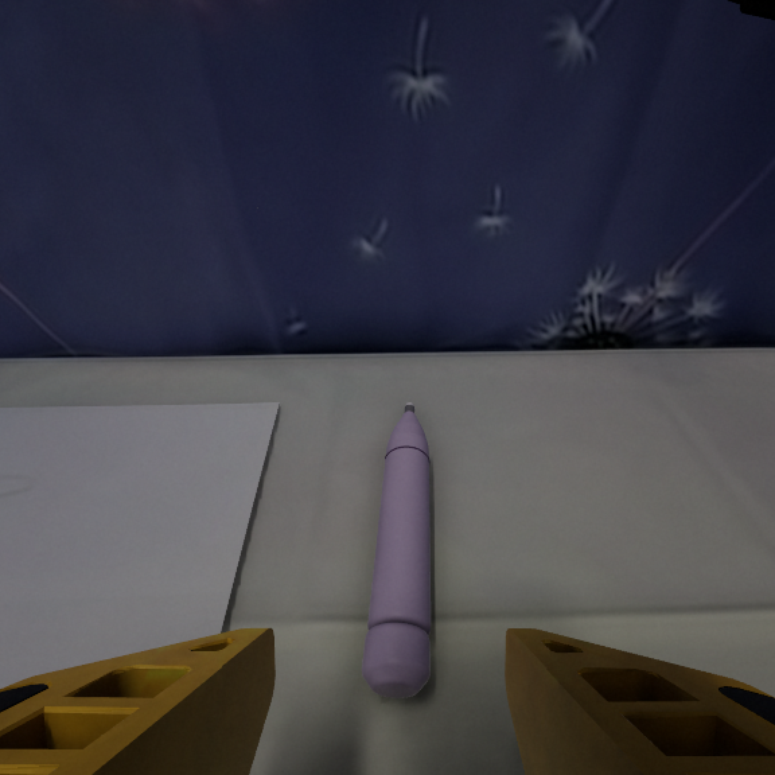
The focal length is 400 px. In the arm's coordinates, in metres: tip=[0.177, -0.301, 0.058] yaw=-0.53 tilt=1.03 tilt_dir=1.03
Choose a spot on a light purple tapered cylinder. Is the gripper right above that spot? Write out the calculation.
Light purple tapered cylinder: at (405, 572)
Spot straight below the gripper: (390, 744)
Gap right in the picture ≈ 0.005 m
Gap up in the picture ≈ 0.041 m
Picture right, in the arm's axes = (cos(yaw), sin(yaw)) = (cos(-0.53), sin(-0.53)) = (0.863, -0.506)
Picture up, in the arm's axes = (-sin(yaw), cos(yaw)) = (0.506, 0.863)
Move = gap right * picture right + gap up * picture up = 0.005 * (0.863, -0.506) + 0.041 * (0.506, 0.863) = (0.025, 0.033) m
Goal = tip + move = (0.177, -0.301) + (0.025, 0.033) = (0.202, -0.268) m
Distance to move = sqrt(0.025^2 + 0.033^2) = 0.041 m
Lined up (within 0.02 m)? 0.041 >= 0.02, so no
